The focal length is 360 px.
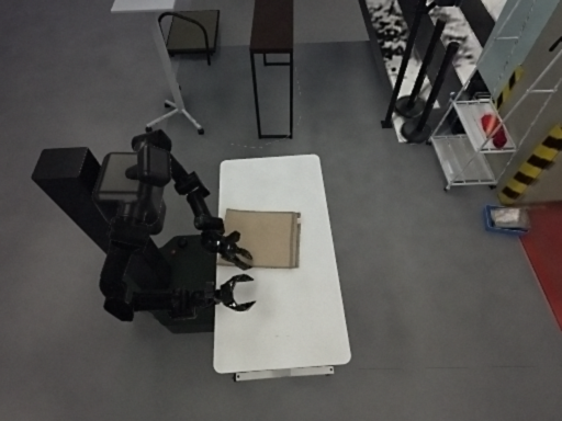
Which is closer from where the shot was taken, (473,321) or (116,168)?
(116,168)

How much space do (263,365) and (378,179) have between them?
2009 millimetres

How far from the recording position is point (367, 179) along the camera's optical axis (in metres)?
3.09

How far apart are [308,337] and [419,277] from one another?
51.60 inches

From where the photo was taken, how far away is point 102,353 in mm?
2353

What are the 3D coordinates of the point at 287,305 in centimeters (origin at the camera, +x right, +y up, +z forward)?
(2.8, -44.6, 170.0)

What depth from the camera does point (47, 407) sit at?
218.9 cm

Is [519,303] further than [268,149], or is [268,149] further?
[268,149]

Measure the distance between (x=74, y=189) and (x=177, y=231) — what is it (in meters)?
1.50

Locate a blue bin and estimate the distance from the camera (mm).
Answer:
(487,222), 2753 mm

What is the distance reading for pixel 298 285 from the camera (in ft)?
5.74

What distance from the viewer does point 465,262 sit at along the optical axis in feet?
8.70

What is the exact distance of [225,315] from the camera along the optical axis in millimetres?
1683

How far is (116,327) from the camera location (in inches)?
96.26

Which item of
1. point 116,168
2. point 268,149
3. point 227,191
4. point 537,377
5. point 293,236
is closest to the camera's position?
point 116,168

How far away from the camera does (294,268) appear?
179.7 centimetres

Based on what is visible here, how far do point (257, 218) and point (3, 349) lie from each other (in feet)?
6.41

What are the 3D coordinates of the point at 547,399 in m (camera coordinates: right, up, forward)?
(1.588, -1.130, 2.159)
